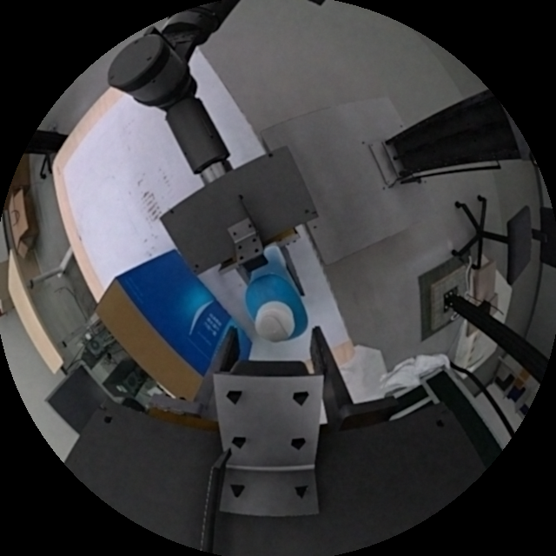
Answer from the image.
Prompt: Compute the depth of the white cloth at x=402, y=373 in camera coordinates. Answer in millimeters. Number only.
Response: 1259

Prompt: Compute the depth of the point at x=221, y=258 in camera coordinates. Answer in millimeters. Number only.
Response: 209

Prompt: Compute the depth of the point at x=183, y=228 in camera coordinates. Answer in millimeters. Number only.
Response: 190

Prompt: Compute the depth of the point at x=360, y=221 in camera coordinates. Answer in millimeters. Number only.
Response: 638

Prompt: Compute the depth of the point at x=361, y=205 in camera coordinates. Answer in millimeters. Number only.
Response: 619

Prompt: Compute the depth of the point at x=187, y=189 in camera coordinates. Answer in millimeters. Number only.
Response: 300

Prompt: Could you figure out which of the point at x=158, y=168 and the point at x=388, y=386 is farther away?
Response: point at x=388, y=386

